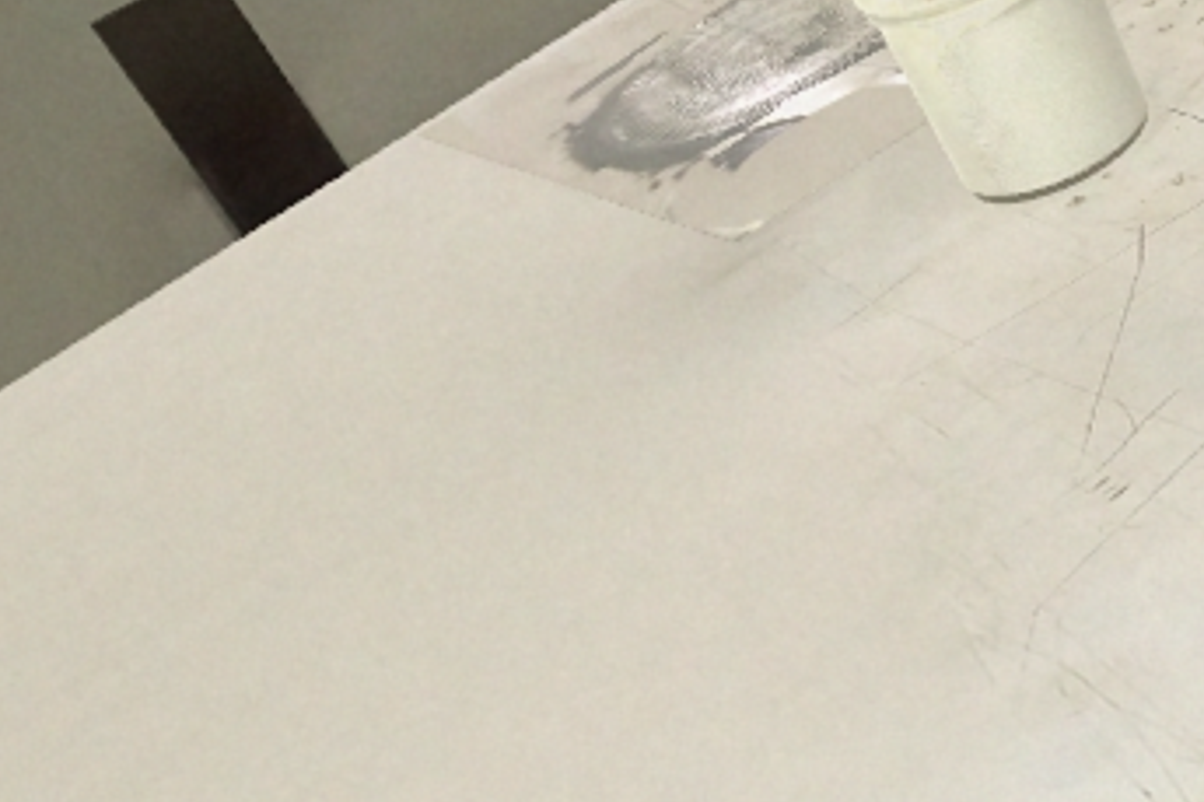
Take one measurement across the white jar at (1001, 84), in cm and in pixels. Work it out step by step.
Real size ≈ 6.0 cm
Edge pixels: (927, 120), (1119, 28)
Apparent size = √((1119 - 927)² + (120 - 28)²) = 213 px
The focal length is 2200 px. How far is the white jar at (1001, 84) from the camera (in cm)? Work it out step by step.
Depth = focal length · real size / apparent size = 2200 · 6.0 / 213 = 62.0 cm
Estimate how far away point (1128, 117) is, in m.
0.628
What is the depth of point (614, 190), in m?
0.806
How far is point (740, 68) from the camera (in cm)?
85.3
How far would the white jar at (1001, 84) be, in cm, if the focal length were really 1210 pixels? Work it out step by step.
Depth = focal length · real size / apparent size = 1210 · 6.0 / 213 = 34.1 cm
